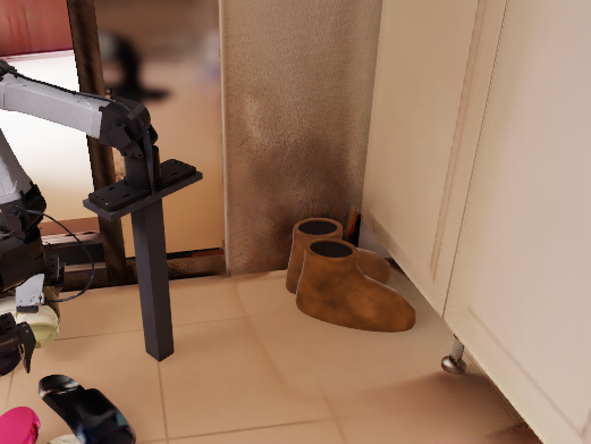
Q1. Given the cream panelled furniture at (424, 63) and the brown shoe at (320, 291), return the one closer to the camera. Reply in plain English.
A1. I'd say the cream panelled furniture.

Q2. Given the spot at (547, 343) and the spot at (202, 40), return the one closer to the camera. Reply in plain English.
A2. I'd say the spot at (547, 343).

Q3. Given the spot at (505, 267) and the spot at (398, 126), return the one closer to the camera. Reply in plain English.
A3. I'd say the spot at (505, 267).

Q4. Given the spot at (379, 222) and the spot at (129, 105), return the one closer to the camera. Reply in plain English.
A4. I'd say the spot at (129, 105).

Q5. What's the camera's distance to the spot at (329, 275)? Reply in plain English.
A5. 125.9 cm from the camera.

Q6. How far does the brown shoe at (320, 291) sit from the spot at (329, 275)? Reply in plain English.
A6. 4.9 cm

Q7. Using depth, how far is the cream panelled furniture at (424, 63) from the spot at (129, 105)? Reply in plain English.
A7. roughly 51.9 cm

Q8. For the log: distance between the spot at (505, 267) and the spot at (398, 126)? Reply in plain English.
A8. I get 37.9 cm.

